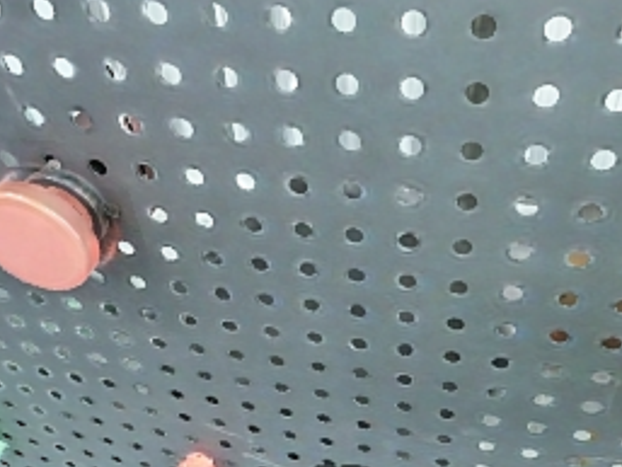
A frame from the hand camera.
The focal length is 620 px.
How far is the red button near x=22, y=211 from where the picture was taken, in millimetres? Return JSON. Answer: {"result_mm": 184}
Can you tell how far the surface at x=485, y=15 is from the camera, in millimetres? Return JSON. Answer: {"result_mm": 139}
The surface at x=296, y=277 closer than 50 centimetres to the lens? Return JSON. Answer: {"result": true}
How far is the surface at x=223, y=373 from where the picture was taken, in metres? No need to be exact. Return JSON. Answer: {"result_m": 0.24}
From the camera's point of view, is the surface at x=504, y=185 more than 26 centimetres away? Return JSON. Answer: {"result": false}
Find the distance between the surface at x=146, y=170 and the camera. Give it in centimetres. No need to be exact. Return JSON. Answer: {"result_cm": 23}
